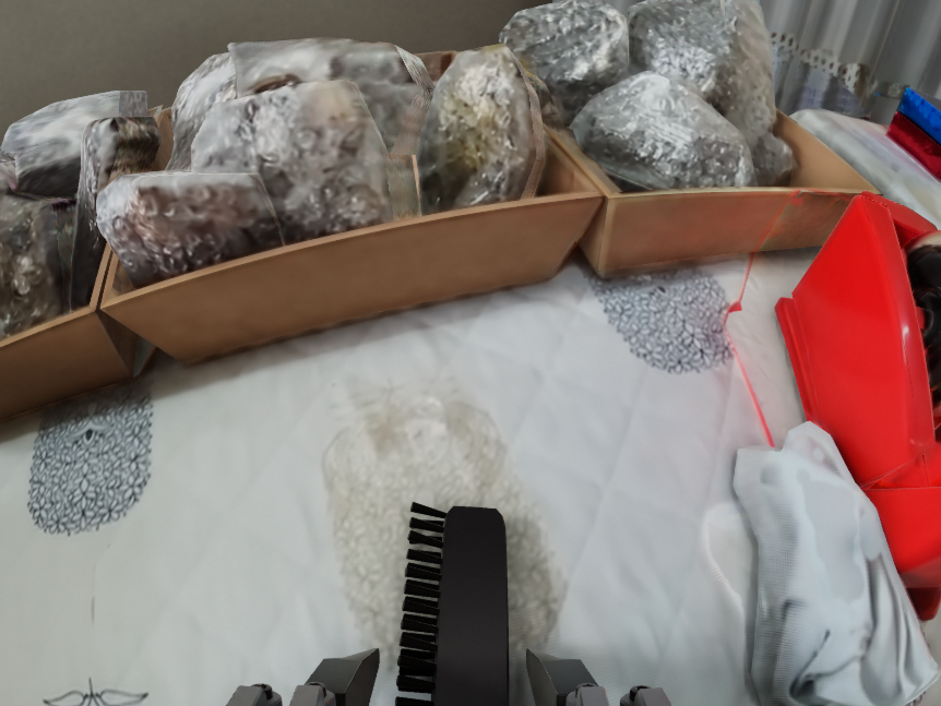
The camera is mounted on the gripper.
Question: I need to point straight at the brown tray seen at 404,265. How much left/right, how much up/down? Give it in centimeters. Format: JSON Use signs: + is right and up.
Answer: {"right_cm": -2.3, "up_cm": 16.5}

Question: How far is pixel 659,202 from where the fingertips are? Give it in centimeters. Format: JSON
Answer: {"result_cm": 23.2}

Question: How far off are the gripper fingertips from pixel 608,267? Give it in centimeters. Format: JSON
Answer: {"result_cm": 22.8}

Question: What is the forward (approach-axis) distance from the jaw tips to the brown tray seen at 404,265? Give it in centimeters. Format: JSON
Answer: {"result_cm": 4.5}

